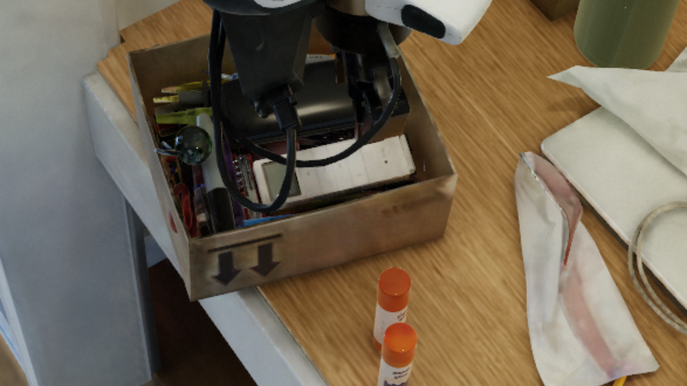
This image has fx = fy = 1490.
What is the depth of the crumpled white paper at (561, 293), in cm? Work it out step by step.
Actual size ≈ 19.0 cm
Endpoints: (514, 195), (605, 383)
Size in pixels = √((605 − 514)² + (383 − 195)²) = 209 px
Depth = focal length × actual size / size in pixels = 1490 × 19.0 / 209 = 135.5 cm
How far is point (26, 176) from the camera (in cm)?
146.8
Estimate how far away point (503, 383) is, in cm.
124.9
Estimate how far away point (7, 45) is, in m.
1.30
